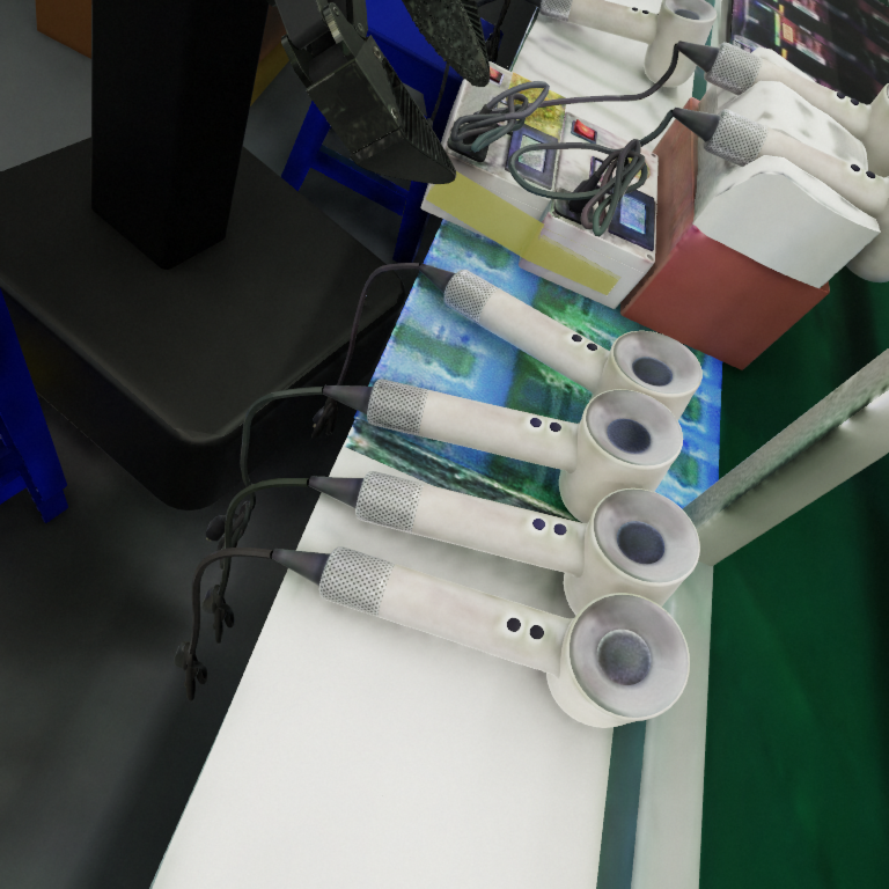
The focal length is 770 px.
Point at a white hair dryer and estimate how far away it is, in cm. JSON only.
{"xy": [533, 332], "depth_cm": 69.6}
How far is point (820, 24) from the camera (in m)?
1.45
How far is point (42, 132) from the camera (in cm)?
178.4
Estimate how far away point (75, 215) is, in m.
1.29
